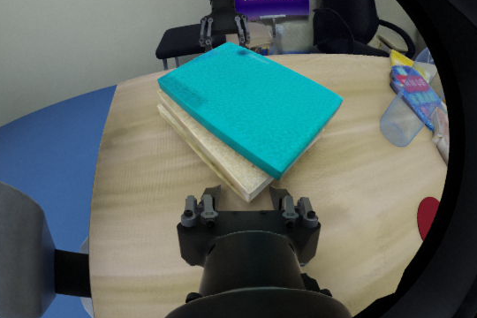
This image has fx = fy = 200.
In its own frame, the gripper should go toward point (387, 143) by 9.9 inches to the right and 1.9 inches up.
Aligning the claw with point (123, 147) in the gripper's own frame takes 7.5 inches to the left and 1.6 inches up.
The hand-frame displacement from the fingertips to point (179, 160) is 3.5 inches to the left, 1.0 inches up and 1.5 inches forward.
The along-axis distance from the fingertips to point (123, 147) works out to 2.1 inches.
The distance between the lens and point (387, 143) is 11.1 inches.
